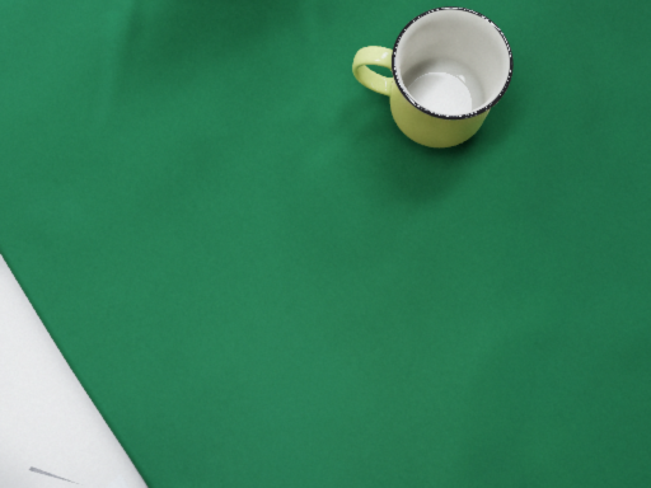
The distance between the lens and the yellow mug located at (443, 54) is 60.0cm.
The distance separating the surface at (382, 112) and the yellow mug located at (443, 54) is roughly 7.4cm.
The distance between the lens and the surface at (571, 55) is 62.0cm.
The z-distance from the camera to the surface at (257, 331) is 57.7cm.
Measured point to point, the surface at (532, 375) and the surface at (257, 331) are 23.4cm apart.
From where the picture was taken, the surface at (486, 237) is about 58.8cm away.
